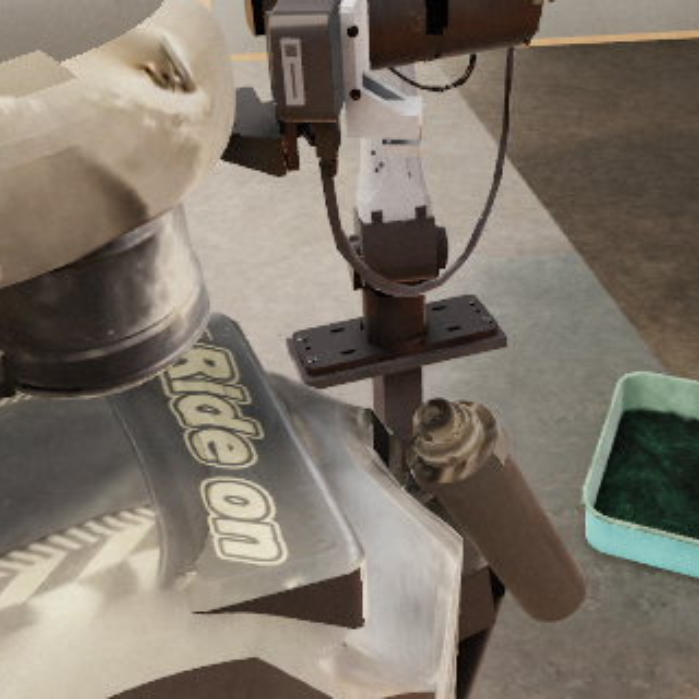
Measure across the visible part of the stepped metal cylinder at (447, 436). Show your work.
Actual size ≈ 4.1 cm
Edge pixels: (419, 458), (476, 416)
Apparent size = √((476 − 419)² + (458 − 416)²) = 71 px
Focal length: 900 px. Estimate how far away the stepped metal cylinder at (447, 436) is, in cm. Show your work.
Depth = focal length × actual size ÷ apparent size = 900 × 4.1 ÷ 71 = 52.0 cm
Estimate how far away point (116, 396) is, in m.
0.481
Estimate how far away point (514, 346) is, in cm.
219.3
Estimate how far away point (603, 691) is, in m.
1.425
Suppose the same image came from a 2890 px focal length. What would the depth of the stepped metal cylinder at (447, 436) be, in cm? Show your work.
Depth = focal length × actual size ÷ apparent size = 2890 × 4.1 ÷ 71 = 166.9 cm
